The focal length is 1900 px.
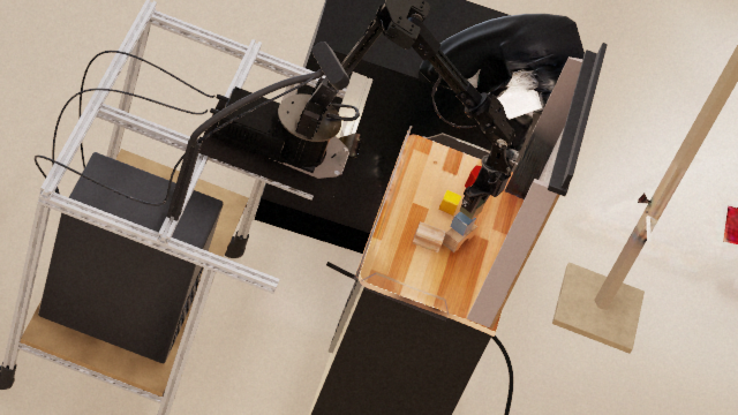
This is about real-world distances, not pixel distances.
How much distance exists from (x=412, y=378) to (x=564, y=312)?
2.468 ft

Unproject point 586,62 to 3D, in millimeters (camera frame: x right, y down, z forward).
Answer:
(370, -246, 3228)

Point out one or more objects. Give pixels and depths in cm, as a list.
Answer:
- plain wooden block (422, 233): 333.2 cm
- wooden arch block (452, 244): 335.0 cm

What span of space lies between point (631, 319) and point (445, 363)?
0.870m

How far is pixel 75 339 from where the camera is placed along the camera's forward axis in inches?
136.65

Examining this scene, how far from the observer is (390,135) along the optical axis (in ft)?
12.454

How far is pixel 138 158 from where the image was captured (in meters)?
3.816

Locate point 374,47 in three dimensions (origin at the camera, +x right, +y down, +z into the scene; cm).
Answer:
(1.0, -31.2, 370.4)

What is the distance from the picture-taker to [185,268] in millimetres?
3291

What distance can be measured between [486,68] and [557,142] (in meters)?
0.389

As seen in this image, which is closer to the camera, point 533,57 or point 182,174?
point 182,174

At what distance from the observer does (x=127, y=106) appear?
3.711 m

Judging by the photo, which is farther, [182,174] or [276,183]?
[276,183]

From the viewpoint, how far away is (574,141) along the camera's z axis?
10.055ft

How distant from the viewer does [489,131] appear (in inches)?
125.07

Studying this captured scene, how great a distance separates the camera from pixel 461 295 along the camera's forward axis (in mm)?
3295

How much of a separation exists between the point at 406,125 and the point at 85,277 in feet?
2.486
